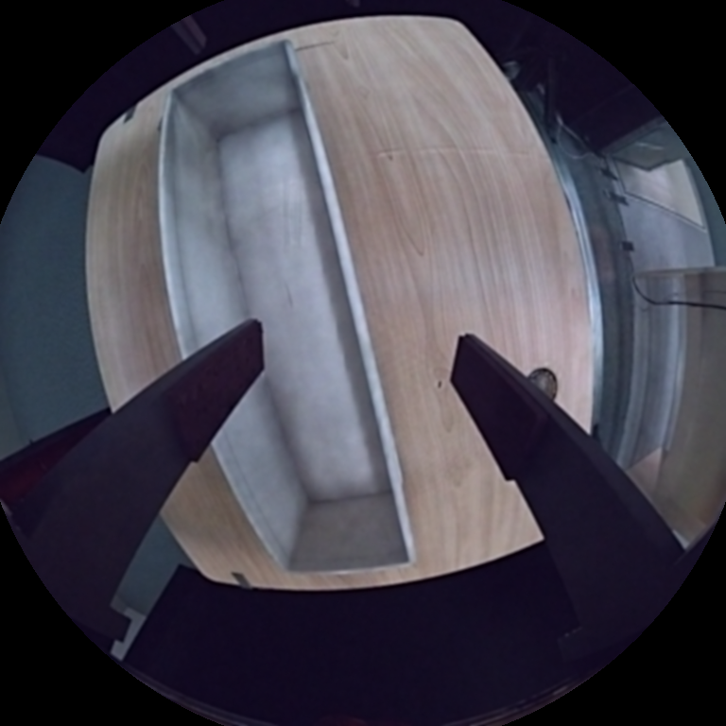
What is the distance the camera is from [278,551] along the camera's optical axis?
0.520ft

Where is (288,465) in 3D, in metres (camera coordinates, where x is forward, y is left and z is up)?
(0.227, 0.068, -0.094)

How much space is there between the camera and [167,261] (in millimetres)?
118

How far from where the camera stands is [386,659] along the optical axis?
0.64 meters

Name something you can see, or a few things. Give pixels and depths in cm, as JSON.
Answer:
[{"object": "long white box", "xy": [289, 239], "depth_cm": 19.4}]

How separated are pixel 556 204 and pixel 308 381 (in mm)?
308

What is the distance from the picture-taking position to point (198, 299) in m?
0.15

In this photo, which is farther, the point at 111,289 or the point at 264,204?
the point at 111,289

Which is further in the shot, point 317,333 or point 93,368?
point 93,368

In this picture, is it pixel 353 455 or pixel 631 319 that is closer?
pixel 353 455

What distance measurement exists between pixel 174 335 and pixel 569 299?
40.8 centimetres

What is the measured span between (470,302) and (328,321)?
0.12m

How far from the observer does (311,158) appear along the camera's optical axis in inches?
7.26

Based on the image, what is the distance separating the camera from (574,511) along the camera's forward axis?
0.104 feet

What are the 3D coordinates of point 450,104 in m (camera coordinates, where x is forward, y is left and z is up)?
(0.177, -0.092, 0.273)

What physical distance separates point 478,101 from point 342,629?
1723mm

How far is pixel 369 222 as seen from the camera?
207mm

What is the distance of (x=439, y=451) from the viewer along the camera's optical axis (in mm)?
243
